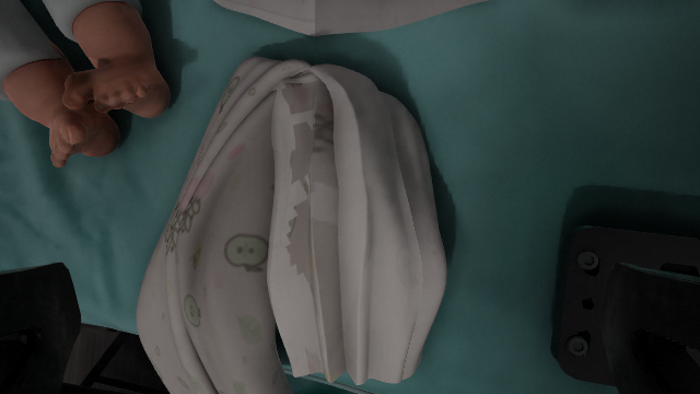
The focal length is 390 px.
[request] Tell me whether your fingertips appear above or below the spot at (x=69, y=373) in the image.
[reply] above
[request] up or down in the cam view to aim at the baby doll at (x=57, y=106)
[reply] up
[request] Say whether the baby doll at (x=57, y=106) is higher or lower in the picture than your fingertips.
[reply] higher
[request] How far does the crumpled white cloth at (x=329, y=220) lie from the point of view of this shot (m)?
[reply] 0.173 m
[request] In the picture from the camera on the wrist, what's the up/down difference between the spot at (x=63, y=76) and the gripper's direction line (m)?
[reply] up 0.032 m
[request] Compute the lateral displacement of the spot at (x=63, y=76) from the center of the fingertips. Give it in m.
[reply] left 0.163 m
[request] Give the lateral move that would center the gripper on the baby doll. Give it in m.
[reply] left 0.162 m
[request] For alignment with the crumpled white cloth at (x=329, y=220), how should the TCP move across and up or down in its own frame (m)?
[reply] left 0.006 m and down 0.026 m
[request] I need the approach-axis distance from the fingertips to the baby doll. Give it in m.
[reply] 0.165 m
